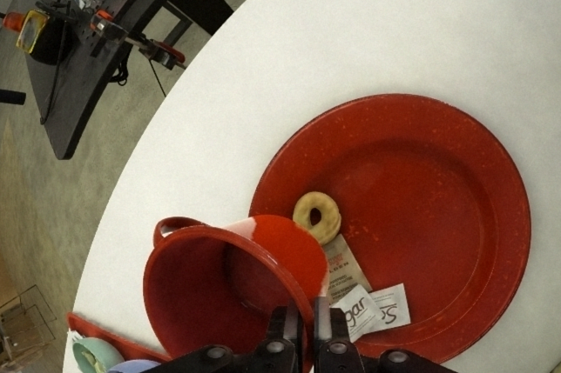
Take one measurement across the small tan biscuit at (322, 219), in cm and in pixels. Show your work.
Physical size ~ 4.2 cm
Edge pixels: (300, 199), (337, 232)
Size in pixels = sqrt((337 - 300)**2 + (232 - 199)**2) = 50 px
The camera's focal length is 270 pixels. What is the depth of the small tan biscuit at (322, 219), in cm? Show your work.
Distance = focal length * physical size / size in pixels = 270 * 4.2 / 50 = 22.7 cm
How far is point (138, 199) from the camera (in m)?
0.270
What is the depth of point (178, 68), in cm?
119.7
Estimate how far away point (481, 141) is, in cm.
18.4
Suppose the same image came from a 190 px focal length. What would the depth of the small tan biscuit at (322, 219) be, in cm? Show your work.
Distance = focal length * physical size / size in pixels = 190 * 4.2 / 50 = 16.0 cm
